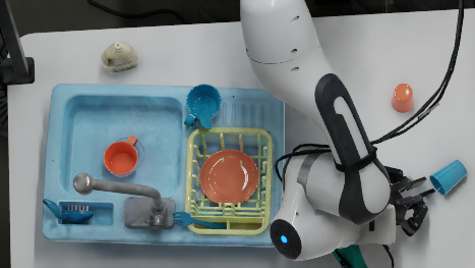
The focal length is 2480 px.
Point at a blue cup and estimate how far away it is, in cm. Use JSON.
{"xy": [447, 180], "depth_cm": 413.5}
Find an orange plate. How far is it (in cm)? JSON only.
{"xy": [218, 181], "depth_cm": 412.6}
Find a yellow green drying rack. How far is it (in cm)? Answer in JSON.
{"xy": [245, 225], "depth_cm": 409.3}
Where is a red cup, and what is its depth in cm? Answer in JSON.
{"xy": [117, 160], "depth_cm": 415.1}
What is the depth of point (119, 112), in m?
4.176
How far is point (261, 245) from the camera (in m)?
4.045
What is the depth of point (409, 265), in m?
4.129
